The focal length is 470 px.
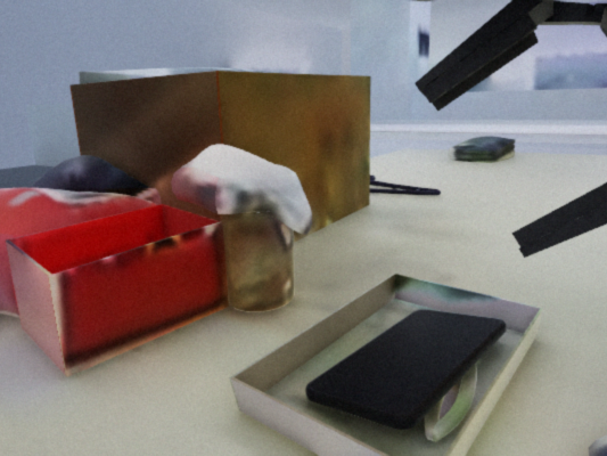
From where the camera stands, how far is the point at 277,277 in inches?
18.23

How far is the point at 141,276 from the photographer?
0.40m

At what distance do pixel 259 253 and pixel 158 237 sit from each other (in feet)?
0.49

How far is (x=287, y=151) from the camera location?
2.126 feet

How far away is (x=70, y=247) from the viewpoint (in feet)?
1.52

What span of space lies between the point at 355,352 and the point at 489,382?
0.10 meters

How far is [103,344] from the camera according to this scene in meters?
0.38

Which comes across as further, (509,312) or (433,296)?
(433,296)

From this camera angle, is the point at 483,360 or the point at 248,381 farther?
the point at 483,360

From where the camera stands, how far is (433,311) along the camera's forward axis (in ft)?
1.41

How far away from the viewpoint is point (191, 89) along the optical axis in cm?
54.1

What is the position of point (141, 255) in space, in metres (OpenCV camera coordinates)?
(-0.135, 0.023, 0.398)

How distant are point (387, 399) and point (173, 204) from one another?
0.41m

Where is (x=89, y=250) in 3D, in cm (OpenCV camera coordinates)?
(-21.4, 2.2, 47.9)

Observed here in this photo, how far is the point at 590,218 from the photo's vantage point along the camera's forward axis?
199 millimetres

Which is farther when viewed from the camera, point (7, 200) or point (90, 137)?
point (90, 137)

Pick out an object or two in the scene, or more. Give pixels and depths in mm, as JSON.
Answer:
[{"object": "red open box", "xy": [158, 273], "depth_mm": 413}, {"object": "black phone", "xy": [411, 381], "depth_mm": 311}, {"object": "brownish cylinder", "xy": [252, 271], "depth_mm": 453}, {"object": "white draped covering", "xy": [208, 176], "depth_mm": 440}]

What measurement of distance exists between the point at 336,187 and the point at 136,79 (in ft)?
1.14
